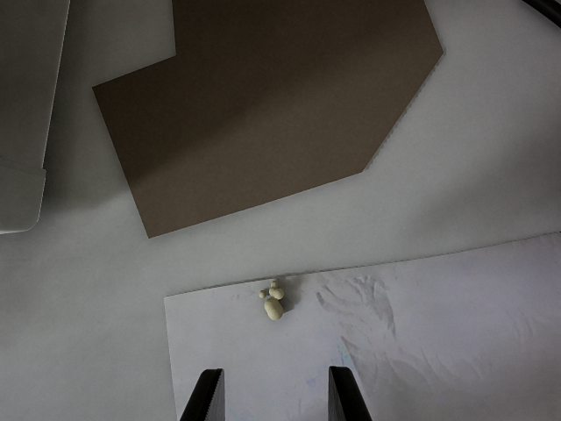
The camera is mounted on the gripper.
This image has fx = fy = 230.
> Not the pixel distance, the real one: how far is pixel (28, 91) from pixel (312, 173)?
about 153 millimeters
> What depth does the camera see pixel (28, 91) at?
about 114 millimeters
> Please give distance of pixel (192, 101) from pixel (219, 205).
about 69 millimeters
